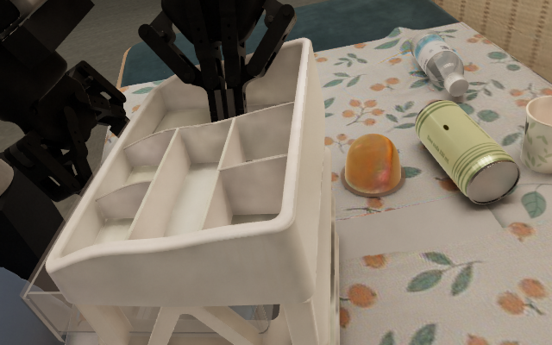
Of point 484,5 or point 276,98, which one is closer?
point 276,98

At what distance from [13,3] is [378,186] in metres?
0.421

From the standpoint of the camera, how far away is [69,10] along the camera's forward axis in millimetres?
350

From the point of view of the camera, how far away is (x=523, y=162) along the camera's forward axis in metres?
0.564

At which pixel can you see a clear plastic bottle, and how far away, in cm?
[423,48], 74.9 cm

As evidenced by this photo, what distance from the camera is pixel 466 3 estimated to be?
1.062 m

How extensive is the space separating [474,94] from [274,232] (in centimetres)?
60.2

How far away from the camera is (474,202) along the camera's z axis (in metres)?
0.515

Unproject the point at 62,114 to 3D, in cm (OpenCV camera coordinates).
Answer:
(-18.5, -5.0, 38.3)

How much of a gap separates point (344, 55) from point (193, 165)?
60.0cm

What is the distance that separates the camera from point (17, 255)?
2.348 ft

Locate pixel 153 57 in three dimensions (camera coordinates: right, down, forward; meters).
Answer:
(-0.277, -0.262, 1.007)

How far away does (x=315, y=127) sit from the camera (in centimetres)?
31.9

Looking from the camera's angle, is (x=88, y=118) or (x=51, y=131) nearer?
(x=51, y=131)

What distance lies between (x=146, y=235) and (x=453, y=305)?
1.027ft

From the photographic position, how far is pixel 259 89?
395 millimetres

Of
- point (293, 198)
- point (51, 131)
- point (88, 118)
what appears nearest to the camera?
point (293, 198)

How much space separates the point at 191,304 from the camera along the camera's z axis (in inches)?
9.97

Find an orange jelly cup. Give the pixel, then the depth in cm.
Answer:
(377, 166), 54.3 cm

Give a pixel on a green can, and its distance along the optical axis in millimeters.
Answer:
(473, 166), 494 millimeters
